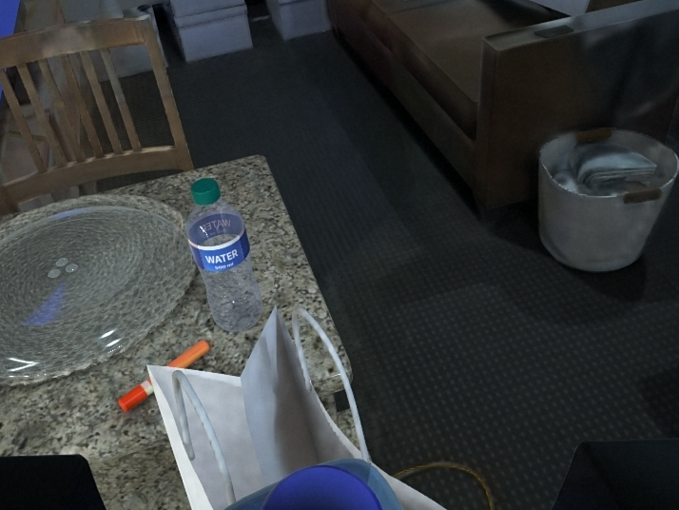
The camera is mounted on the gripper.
Prompt: Which of the two, the hamper seen at (637, 200) or the chair seen at (136, 158), is further from the camera?
Response: the hamper

Prompt: Along the viewing direction, how far away is the clear water bottle seen at (230, 277)? Round it. Write numbers in words.
Response: seventy-three centimetres

Prompt: How far is the hamper seen at (637, 200) located from the round plate seen at (83, 268)? Round it. Write numbers in words.
Response: one hundred sixty-three centimetres

Prompt: Which of the round plate seen at (83, 268) or the surface at (497, 361) is the shorter distance from the camera?
Response: the round plate seen at (83, 268)

Prompt: Find the depth of the surface at (116, 494). Round it. Write numbers in words.
Response: seventy-seven centimetres

Prompt: Is the surface at (325, 497) further away from the camera than the surface at (276, 434)? (Y/N)
Response: N

